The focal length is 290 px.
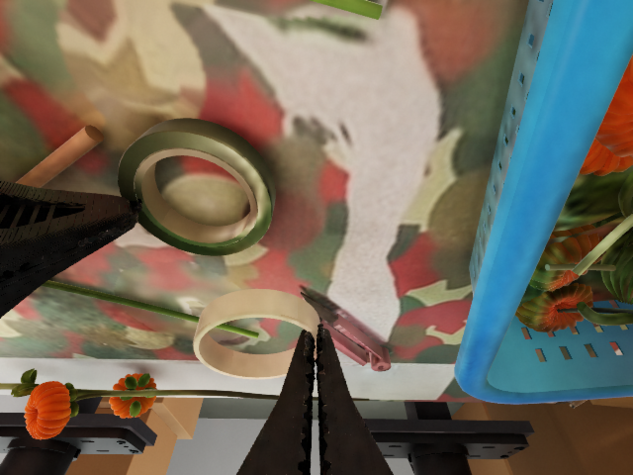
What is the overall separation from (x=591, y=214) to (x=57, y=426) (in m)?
0.30

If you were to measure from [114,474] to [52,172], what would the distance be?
1.41 meters

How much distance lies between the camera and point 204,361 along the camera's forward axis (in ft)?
0.38

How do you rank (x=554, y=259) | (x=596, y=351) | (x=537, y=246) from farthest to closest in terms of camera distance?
(x=596, y=351)
(x=554, y=259)
(x=537, y=246)

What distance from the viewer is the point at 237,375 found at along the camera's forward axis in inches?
4.95

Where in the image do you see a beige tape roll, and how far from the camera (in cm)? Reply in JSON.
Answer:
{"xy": [263, 302], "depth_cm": 10.2}

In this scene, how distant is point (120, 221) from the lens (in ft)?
0.36

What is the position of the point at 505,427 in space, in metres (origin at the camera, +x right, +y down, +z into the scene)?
(0.220, 0.220, 0.339)

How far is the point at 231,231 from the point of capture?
0.14 meters

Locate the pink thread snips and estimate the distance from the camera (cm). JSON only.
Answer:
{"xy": [352, 351], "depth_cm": 21.5}

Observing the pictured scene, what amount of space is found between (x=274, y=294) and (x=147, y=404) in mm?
221

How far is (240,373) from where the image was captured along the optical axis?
127mm

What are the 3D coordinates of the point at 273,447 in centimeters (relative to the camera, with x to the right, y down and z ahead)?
(-1.0, 5.1, 7.0)

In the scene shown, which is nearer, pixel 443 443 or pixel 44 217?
pixel 44 217

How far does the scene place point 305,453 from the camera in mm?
69

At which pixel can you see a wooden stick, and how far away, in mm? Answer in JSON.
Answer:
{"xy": [49, 169], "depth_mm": 119}

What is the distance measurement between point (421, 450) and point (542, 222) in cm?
37.1

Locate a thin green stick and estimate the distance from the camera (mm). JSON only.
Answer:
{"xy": [48, 283], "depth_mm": 173}

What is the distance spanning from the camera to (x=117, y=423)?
1.068ft

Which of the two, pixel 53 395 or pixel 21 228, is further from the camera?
pixel 53 395

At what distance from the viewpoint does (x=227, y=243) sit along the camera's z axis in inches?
5.43

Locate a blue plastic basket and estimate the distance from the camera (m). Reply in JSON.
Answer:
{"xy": [574, 83], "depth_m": 0.046}

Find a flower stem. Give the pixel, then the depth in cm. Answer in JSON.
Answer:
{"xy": [55, 398], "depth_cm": 18.5}
